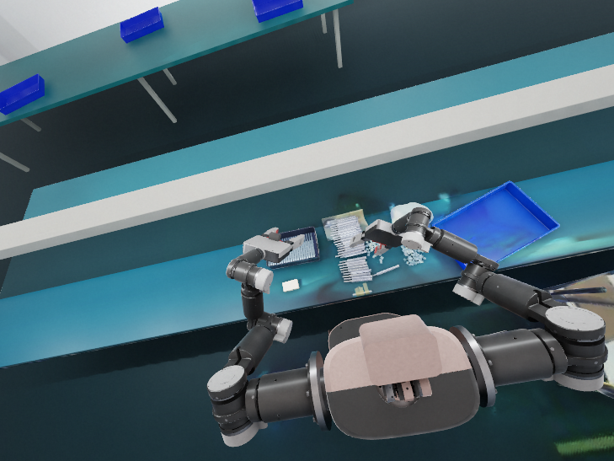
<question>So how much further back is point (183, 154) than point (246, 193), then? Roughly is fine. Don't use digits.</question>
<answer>one hundred thirty-six centimetres</answer>
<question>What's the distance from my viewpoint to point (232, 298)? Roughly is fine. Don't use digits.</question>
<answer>one hundred thirty-six centimetres</answer>
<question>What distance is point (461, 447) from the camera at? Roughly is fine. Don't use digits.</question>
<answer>one hundred forty-four centimetres</answer>
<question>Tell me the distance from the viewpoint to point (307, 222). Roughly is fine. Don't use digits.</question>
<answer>one hundred forty-six centimetres</answer>
